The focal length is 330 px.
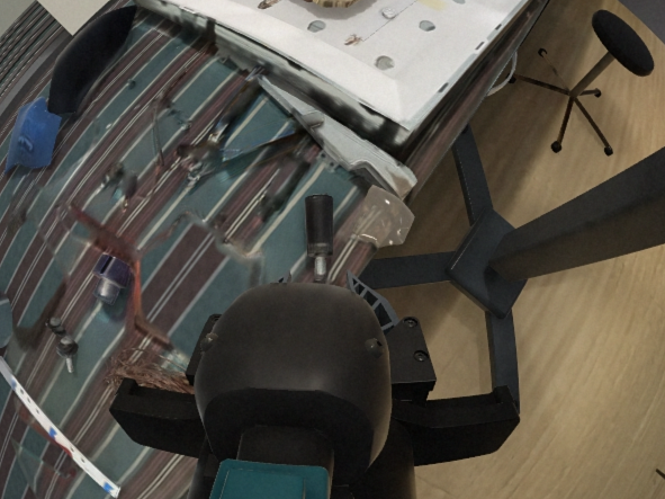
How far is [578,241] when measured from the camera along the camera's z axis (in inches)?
20.25

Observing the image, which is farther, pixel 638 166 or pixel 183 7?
pixel 638 166

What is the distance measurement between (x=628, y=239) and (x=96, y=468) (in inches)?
30.30

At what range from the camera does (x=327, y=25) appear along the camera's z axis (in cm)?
27.2

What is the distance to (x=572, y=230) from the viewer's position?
0.52 metres

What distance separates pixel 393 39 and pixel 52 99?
0.37m

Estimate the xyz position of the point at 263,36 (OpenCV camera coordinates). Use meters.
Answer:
(-0.060, -0.187, 0.248)

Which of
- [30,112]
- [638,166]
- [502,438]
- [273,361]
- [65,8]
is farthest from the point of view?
[638,166]

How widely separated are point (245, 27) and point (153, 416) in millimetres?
306

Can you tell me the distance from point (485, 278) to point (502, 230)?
0.17m

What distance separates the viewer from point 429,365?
104 mm

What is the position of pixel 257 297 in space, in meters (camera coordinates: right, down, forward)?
(-0.011, 0.007, 0.049)

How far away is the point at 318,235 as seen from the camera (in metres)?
0.23

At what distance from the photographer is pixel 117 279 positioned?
21.8 cm

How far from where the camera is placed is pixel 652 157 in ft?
1.12

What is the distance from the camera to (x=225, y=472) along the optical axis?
0.03 meters

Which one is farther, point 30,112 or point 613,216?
point 613,216
